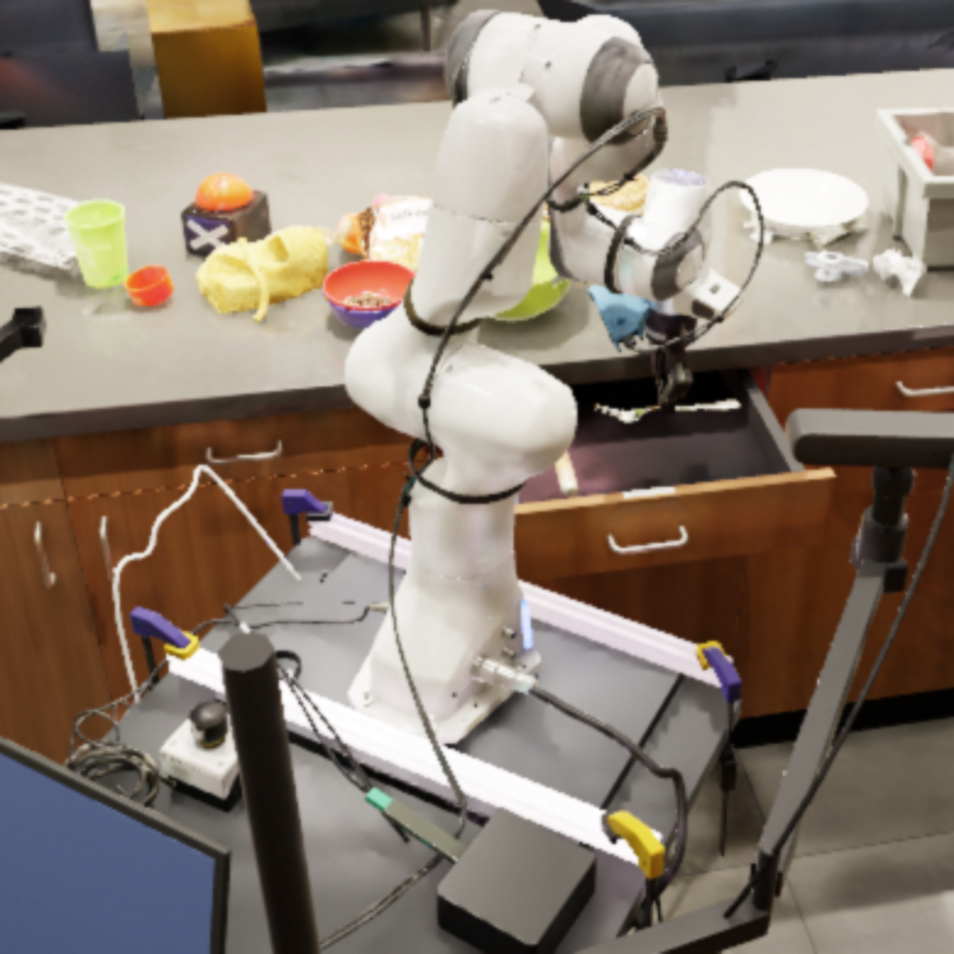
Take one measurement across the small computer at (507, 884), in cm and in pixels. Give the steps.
Actual span ≈ 12.2 cm
Opposite edges: (459, 858), (574, 922)
Span in pixels = √((574 − 459)² + (922 − 858)²) = 132 px
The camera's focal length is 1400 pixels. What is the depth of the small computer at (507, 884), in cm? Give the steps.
Distance from the camera = focal length × actual span ÷ span in pixels = 1400 × 12.2 ÷ 132 = 129.4 cm
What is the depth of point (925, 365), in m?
2.12
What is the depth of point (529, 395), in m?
1.32
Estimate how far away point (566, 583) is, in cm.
224.0
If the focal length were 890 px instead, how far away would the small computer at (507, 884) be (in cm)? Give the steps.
Distance from the camera = focal length × actual span ÷ span in pixels = 890 × 12.2 ÷ 132 = 82.3 cm
